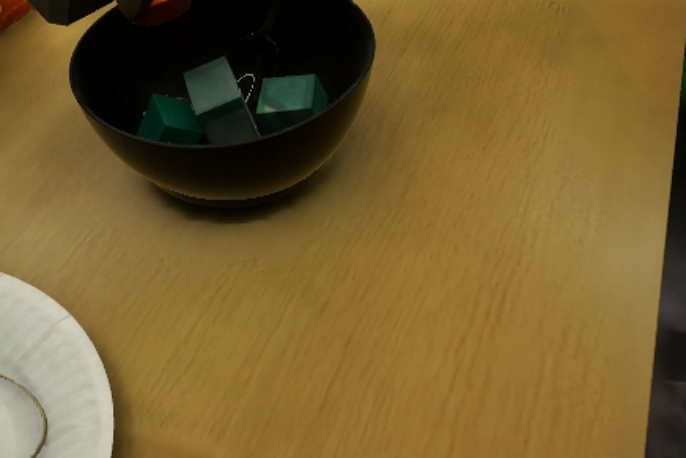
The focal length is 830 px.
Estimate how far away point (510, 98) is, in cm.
52.6
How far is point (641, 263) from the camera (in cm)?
42.3
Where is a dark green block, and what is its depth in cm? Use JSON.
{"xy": [228, 103], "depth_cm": 45.1}
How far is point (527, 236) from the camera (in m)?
0.44
